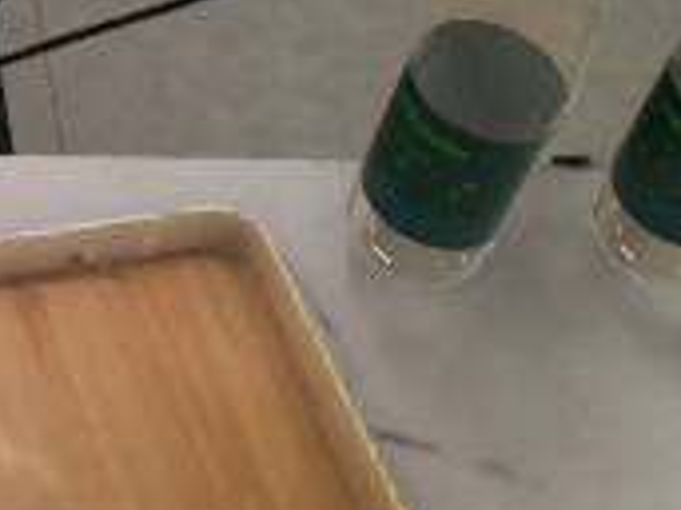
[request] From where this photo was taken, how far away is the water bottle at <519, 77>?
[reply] ~32.5 in
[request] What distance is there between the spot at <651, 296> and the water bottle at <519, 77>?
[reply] ~6.4 in
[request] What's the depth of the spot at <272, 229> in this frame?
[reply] ~36.3 in
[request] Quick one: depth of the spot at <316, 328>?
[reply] ~35.3 in
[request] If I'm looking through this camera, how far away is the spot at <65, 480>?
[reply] ~32.0 in
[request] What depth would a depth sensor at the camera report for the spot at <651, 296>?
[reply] ~37.6 in
